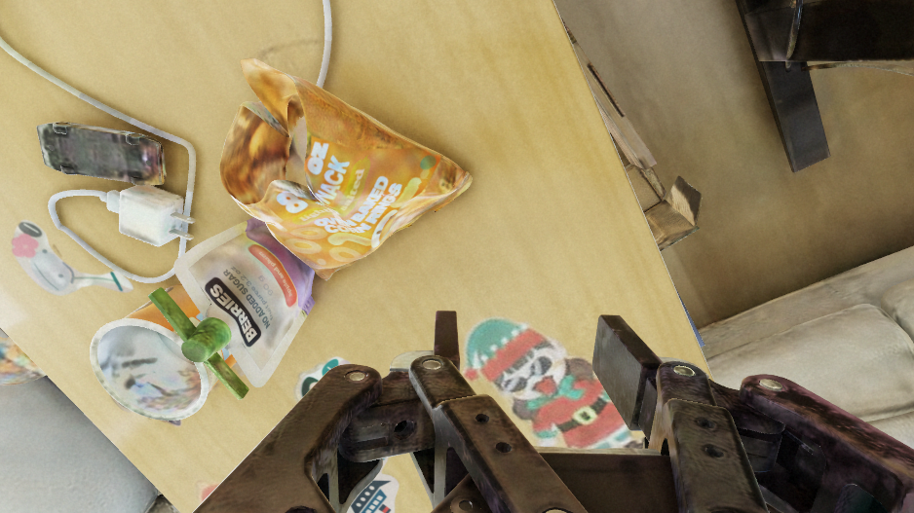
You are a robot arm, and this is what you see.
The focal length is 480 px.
Say whether the small white charger plug is left of the gripper.
Options: No | Yes
Yes
Find: distance between gripper tips and the black toy car at (104, 151).
Options: 151 mm | 297 mm
297 mm
Shift needed to aim at the orange snack bag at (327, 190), excluding any forward motion?
Options: 84 mm to the left, 40 mm down | 84 mm to the right, 40 mm down | 84 mm to the right, 40 mm up | 84 mm to the left, 40 mm up
84 mm to the left, 40 mm up
